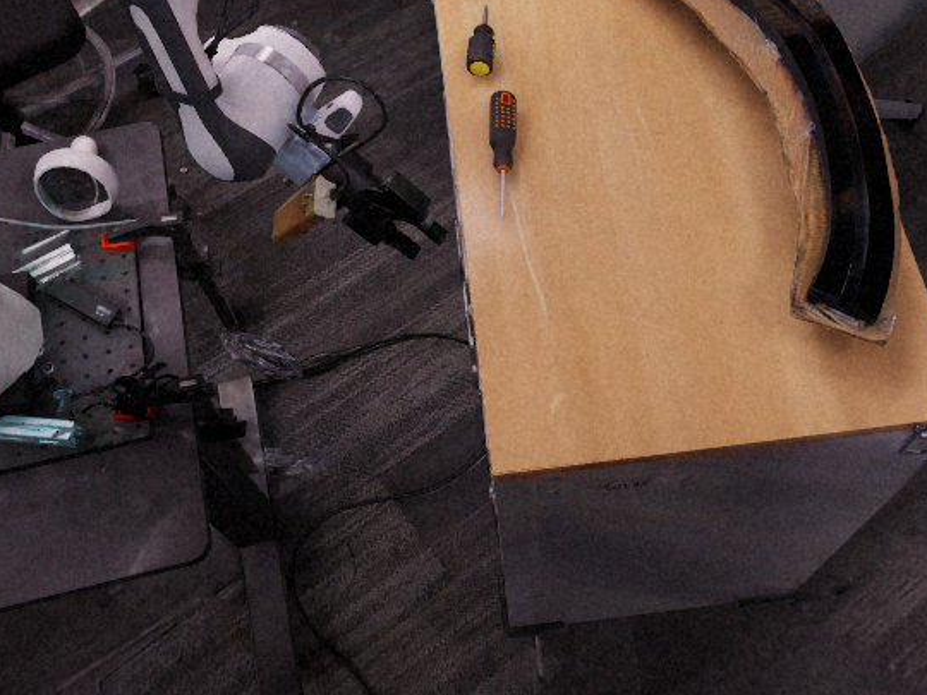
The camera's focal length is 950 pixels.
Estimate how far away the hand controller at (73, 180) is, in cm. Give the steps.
Physical span ≈ 9.0 cm
Edge pixels: (52, 151), (98, 215)
Span in pixels = √((98 − 52)² + (215 − 151)²) = 79 px
Distance = focal length × physical span / span in pixels = 950 × 9.0 / 79 = 108.2 cm
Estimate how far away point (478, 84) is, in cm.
108.9
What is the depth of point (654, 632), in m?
1.67
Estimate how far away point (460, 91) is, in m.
1.08
